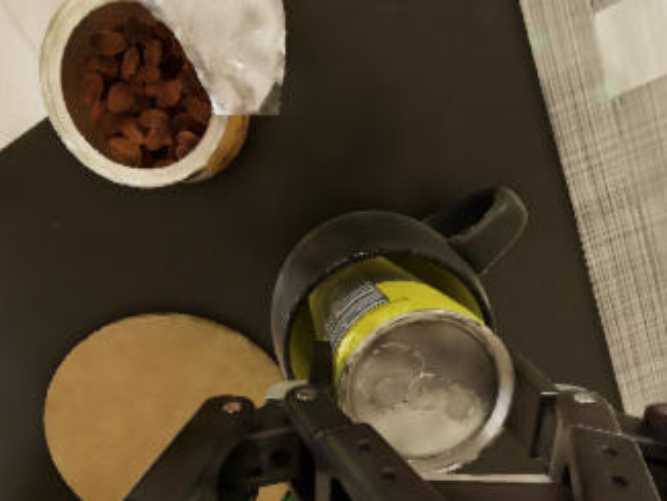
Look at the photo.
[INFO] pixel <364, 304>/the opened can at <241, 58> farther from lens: The opened can at <241, 58>
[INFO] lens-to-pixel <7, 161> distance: 25.8 centimetres
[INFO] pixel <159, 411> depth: 28.2 centimetres
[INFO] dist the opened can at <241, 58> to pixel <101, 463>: 28.4 centimetres
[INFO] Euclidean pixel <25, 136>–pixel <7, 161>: 2.0 centimetres
